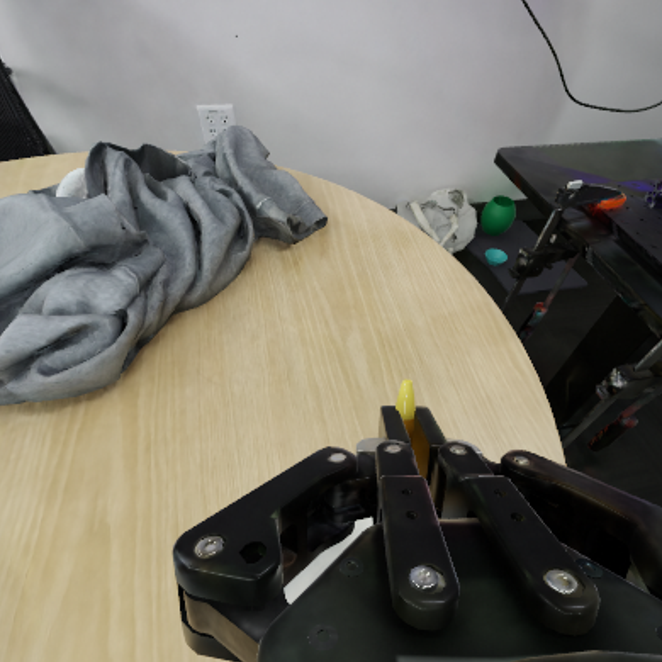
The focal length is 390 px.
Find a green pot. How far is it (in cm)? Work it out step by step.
Position in the image: (501, 219)
Edges: (489, 233), (507, 197)
Apparent span = √((507 − 489)² + (233 − 197)²) = 40 px
Actual span ≈ 17.6 cm
Distance from the camera = focal length × actual span ÷ apparent span = 390 × 17.6 ÷ 40 = 171.6 cm
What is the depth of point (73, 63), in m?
1.139
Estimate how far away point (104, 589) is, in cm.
26.0
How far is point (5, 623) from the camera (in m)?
0.246
